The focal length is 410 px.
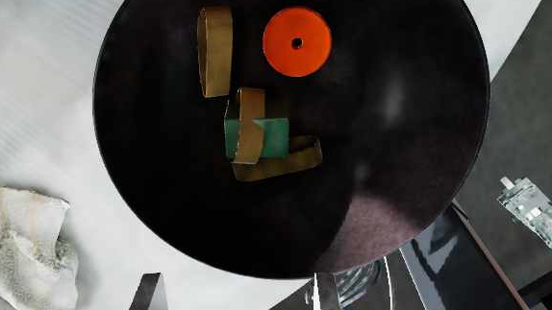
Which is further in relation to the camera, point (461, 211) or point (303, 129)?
point (461, 211)

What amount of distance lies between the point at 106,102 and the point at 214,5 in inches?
2.89

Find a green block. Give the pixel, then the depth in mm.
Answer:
[274,117], 210 mm

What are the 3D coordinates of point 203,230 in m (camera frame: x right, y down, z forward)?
(-0.040, 0.042, 0.223)

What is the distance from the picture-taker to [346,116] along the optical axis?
0.242 meters

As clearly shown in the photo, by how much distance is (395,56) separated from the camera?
216 millimetres

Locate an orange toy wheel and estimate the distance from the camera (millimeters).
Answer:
[305, 63], 218 millimeters

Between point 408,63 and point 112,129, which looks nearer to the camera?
point 112,129

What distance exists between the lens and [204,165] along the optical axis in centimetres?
24.3

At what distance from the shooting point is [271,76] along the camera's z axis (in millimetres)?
229

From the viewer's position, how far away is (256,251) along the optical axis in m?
0.228

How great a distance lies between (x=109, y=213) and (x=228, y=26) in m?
0.160

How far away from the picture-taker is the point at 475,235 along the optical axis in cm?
46.2

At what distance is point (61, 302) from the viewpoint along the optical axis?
0.887ft

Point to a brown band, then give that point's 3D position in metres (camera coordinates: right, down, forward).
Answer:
(244,153), at (-0.016, -0.001, 0.213)

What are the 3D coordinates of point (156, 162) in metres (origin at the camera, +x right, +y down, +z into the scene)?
(-0.064, 0.004, 0.218)

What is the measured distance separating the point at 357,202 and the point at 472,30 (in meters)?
0.116

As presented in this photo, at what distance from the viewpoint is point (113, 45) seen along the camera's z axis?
0.533ft

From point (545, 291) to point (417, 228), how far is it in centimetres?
129.9

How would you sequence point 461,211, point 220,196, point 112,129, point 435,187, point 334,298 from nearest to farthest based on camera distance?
point 334,298, point 112,129, point 435,187, point 220,196, point 461,211
